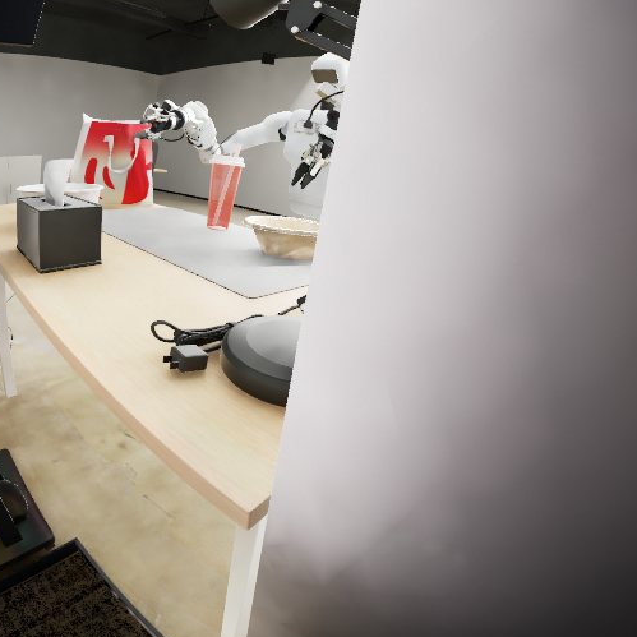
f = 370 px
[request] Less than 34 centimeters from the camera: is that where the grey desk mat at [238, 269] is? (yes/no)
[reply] No
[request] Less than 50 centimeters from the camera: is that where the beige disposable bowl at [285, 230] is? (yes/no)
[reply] No
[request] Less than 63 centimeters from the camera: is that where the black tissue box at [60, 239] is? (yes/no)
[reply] Yes
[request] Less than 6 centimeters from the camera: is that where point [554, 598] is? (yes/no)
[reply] No
